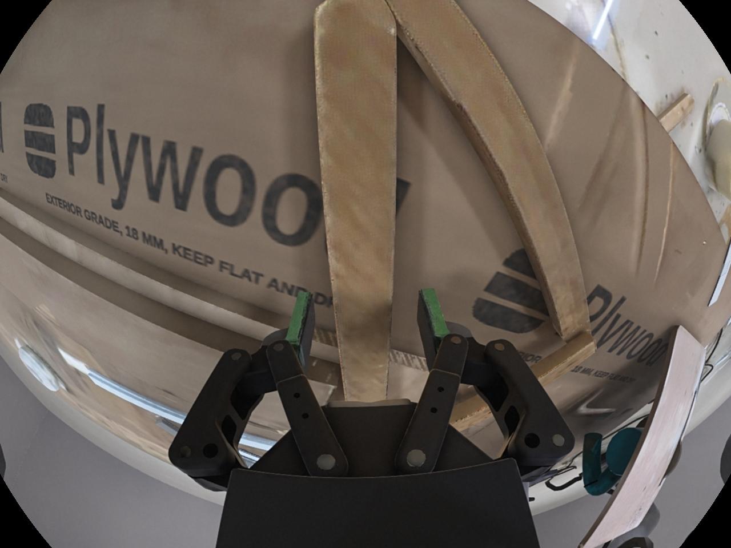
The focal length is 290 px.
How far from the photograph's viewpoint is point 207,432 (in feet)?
0.256

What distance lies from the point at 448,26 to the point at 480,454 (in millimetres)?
168

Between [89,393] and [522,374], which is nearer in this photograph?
[522,374]

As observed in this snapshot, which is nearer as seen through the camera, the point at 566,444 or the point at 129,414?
the point at 566,444

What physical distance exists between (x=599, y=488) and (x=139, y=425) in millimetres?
928

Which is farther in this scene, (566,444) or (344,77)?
(344,77)

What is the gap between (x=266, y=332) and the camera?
206 mm

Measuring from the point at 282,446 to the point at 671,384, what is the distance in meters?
0.445

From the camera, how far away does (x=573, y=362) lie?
19.1cm

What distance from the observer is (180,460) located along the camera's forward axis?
6.7cm

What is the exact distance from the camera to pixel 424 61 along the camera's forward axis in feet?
0.336

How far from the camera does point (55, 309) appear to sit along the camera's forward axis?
19.1 centimetres

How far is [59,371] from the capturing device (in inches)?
15.10

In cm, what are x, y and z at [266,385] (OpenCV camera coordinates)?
(-4.4, 4.9, 11.6)

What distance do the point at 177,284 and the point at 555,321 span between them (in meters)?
0.298

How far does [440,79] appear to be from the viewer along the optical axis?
10.4 centimetres

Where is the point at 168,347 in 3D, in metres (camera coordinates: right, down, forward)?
(-0.164, 0.062, 0.195)
